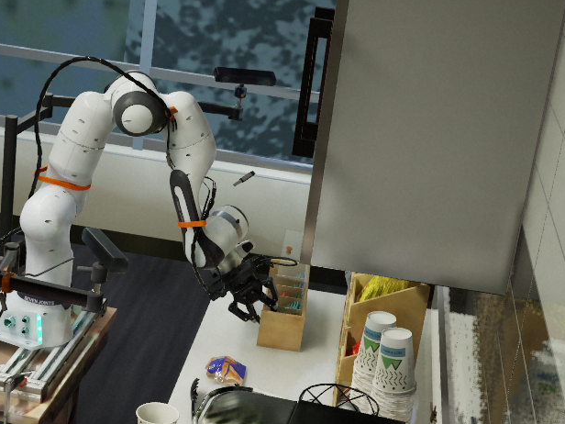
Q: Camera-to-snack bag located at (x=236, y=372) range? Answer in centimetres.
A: 284 cm.
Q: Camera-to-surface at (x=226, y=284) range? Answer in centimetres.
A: 293 cm.
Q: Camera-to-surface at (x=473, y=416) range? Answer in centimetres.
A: 219 cm.
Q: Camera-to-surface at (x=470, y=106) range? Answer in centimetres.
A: 189 cm.
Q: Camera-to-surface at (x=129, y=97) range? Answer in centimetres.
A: 266 cm.
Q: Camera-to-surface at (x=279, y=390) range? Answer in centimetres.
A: 284 cm.
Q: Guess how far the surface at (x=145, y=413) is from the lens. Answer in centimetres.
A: 248 cm.
